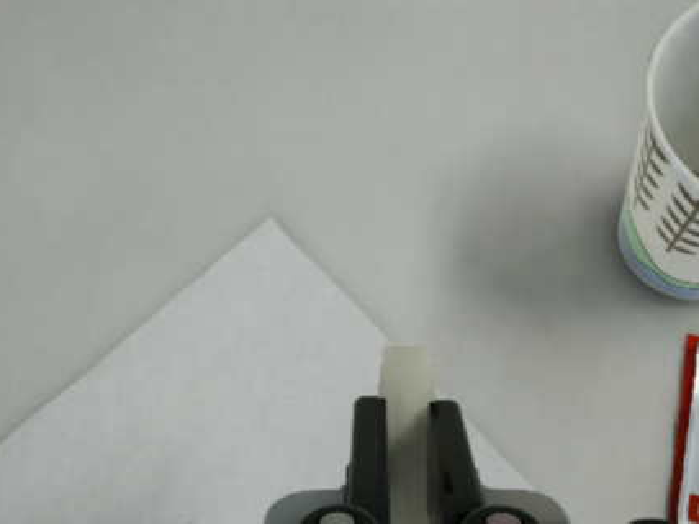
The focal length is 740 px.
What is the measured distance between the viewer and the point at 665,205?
0.25 m

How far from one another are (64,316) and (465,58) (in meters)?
0.23

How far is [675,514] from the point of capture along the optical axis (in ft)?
0.95

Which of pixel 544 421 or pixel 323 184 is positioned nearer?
pixel 544 421

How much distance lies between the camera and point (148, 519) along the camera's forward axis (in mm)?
314

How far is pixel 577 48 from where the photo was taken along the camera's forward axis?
1.223 ft

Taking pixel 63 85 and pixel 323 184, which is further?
pixel 63 85

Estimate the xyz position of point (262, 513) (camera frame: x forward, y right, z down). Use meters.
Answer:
(0.309, -0.036, 0.104)

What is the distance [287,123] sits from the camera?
37.8cm

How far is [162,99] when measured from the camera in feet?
1.29

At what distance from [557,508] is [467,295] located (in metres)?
0.22

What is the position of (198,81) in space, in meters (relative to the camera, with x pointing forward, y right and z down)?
(0.394, -0.079, -0.095)

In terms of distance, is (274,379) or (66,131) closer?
(274,379)

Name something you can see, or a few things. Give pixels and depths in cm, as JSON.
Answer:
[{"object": "flat red rectangle", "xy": [685, 405], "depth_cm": 30.3}]

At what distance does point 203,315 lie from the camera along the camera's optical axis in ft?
1.13

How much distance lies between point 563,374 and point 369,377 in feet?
0.28

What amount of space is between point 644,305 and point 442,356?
3.60 inches

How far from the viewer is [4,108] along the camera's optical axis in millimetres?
403
